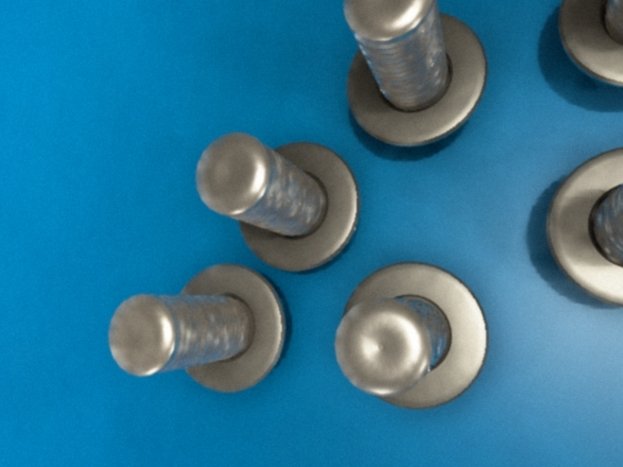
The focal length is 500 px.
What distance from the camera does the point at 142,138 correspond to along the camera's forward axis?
0.161m

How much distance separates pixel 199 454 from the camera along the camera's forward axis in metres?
0.140

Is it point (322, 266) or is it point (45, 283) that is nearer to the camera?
point (322, 266)

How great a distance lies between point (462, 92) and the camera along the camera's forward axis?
0.115 m

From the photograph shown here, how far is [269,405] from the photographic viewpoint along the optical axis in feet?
0.442

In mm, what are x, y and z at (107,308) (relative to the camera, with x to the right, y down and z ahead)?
(-65, 24, 157)

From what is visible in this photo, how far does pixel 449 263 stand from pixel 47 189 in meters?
0.137

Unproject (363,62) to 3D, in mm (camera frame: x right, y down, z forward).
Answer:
(13, -42, 124)

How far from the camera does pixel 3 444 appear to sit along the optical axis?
0.538 feet

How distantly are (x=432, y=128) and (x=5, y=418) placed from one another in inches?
6.53

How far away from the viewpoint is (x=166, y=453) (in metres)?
0.143

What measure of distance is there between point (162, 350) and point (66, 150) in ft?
0.357

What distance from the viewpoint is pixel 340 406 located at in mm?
128

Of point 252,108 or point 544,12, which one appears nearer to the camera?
point 544,12

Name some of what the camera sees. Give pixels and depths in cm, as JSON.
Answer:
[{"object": "metal fastener", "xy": [471, 79], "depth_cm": 11.4}]

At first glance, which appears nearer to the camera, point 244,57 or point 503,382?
point 503,382

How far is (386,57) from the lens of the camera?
0.094 m
